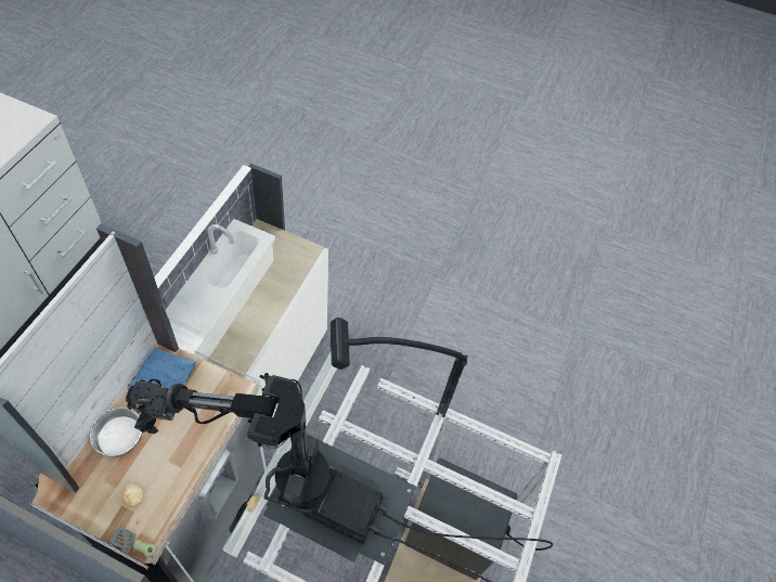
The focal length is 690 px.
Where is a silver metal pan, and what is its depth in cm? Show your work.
Location: (107, 434)
Edge pixels: (116, 407), (116, 458)
Span in pixels = 458 - 407 = 51 px
Physical span ~ 10.6 cm
Depth = focal length * physical span / span in pixels = 690 * 10.6 / 51 = 143.4 cm
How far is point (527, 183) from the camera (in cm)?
272.0
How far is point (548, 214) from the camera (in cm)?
263.4
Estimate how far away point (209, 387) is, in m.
1.493
